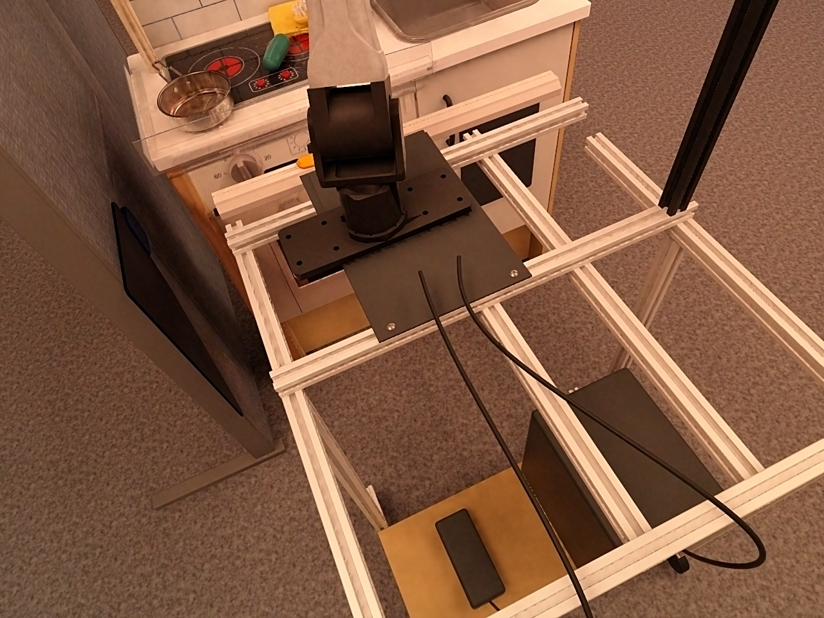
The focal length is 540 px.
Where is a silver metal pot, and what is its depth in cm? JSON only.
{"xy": [201, 95], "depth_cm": 75.4}
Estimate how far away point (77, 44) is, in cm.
92.6
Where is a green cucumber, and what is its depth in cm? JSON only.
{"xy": [275, 48], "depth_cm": 76.0}
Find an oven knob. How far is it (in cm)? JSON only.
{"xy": [238, 165], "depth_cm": 73.5}
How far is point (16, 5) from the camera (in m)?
0.70
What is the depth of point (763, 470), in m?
0.40
